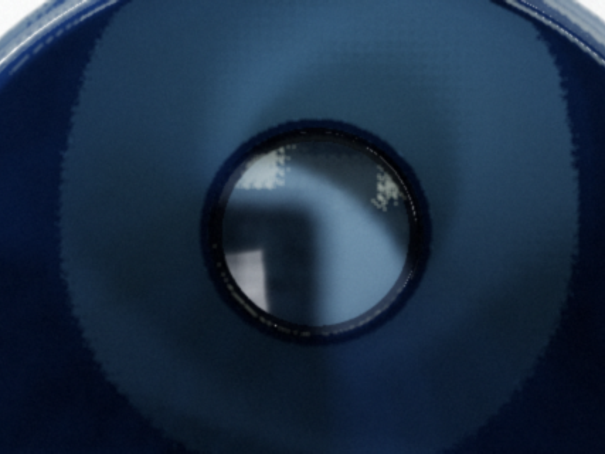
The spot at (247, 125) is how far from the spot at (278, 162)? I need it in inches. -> 0.8 in
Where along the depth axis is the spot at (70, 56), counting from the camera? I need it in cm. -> 7.1 cm
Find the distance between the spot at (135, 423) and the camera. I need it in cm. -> 11.6 cm
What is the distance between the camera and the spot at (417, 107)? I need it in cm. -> 11.9 cm
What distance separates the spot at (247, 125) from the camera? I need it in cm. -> 14.2 cm
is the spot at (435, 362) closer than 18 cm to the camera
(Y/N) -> Y
